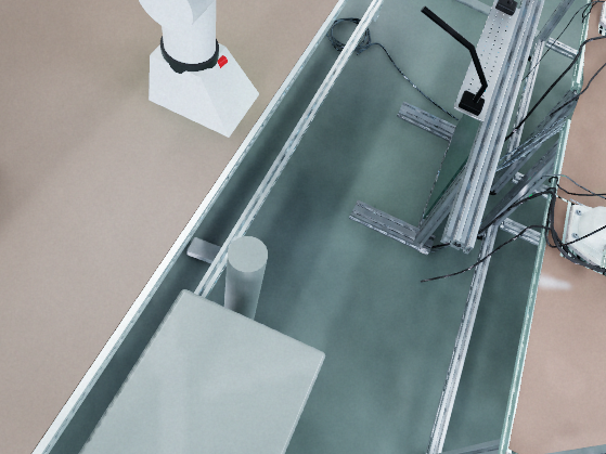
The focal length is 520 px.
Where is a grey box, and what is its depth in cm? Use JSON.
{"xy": [245, 414], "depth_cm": 110.9}
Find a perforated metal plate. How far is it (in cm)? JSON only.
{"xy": [501, 69], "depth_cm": 170.2}
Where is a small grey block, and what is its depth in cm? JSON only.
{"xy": [208, 253], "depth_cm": 189.2}
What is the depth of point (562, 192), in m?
1.523
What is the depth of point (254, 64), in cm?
145.4
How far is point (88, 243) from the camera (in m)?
1.099
